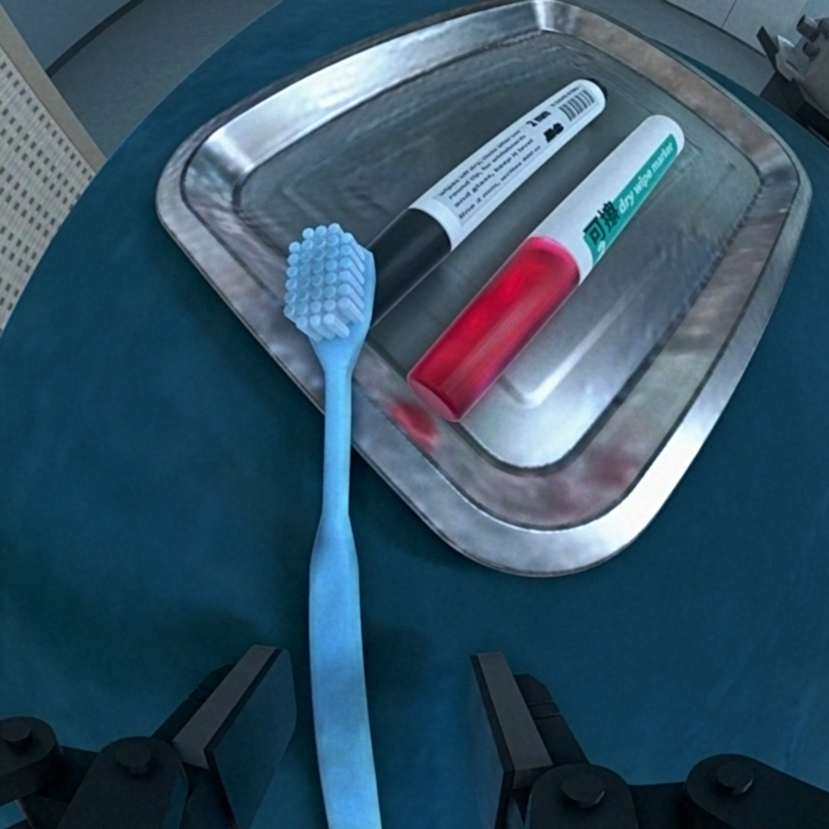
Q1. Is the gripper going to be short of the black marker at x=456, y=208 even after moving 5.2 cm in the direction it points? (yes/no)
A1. No.

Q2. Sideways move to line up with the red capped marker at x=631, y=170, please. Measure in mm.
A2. 76 mm to the right.

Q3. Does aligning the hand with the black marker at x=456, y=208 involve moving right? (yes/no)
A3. Yes.

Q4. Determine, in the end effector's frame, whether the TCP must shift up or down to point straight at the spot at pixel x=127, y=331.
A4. Up.

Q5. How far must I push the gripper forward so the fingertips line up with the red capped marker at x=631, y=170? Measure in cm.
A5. 3 cm.

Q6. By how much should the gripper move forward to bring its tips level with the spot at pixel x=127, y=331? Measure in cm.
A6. 4 cm.

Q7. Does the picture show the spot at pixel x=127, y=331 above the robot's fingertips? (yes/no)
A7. Yes.

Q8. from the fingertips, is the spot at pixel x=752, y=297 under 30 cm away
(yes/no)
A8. Yes.

